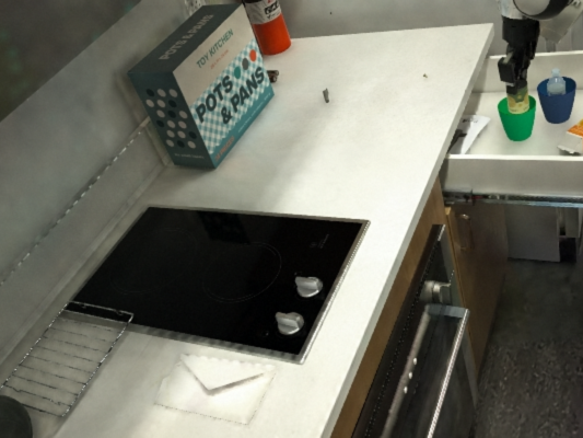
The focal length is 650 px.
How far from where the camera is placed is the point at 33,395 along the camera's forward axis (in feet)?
3.400

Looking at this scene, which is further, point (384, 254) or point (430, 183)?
point (430, 183)

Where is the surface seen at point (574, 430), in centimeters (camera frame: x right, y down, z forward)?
(71.6, 53.5, 163.1)

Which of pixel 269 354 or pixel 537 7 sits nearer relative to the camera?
pixel 269 354

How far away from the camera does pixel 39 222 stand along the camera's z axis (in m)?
1.200

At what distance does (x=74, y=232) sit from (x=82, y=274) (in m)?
0.082

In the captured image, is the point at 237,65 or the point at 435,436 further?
the point at 237,65

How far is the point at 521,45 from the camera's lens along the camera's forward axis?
1.256 metres

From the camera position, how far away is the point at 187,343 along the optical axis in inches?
40.27

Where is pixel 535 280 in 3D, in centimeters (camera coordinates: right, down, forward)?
(76.2, 19.3, 201.7)

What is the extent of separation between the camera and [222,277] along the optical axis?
43.52 inches

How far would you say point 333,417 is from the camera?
33.90 inches

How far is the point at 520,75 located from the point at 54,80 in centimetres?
93.0

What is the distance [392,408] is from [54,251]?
674 millimetres

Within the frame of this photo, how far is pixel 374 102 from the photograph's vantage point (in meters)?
1.396

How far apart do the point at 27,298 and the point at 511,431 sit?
1.234 metres

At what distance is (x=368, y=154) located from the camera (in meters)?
1.259
